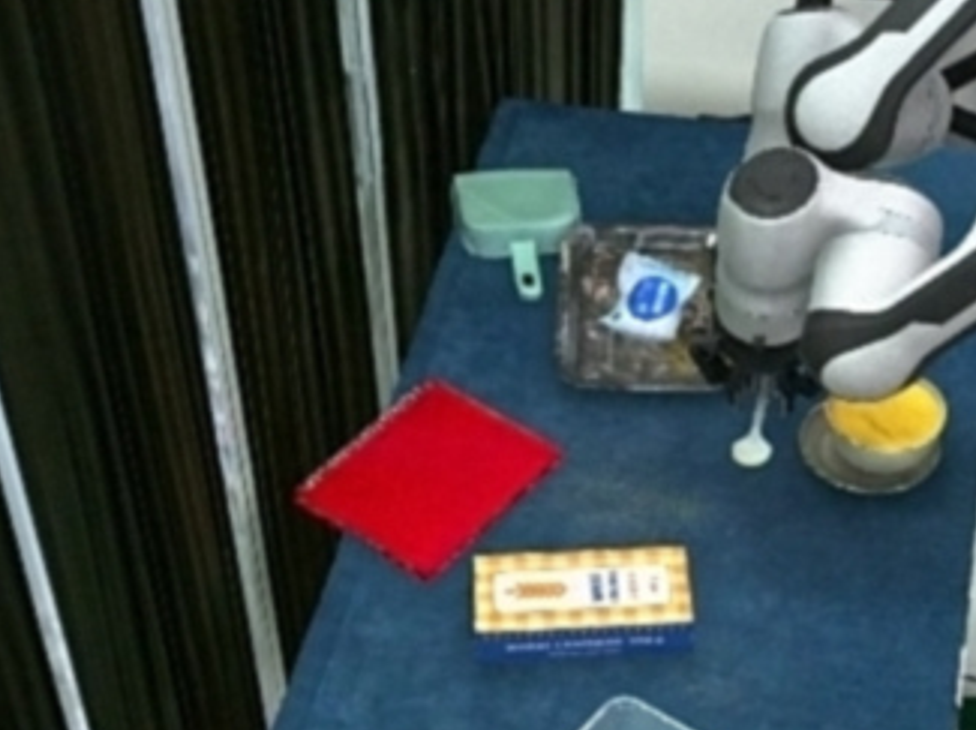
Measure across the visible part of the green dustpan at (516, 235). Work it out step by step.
True size ≈ 11.6 cm
Endpoints: (459, 235), (564, 235)
Size in the image = 564 − 459 = 105 px
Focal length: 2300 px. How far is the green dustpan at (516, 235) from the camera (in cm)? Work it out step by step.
Distance from the camera = focal length × true size / size in the image = 2300 × 11.6 / 105 = 254.1 cm
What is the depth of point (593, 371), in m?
2.42
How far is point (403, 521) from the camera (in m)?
2.28
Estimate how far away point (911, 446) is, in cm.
226.7
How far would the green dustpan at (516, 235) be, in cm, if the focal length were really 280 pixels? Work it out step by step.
Distance from the camera = focal length × true size / size in the image = 280 × 11.6 / 105 = 30.9 cm
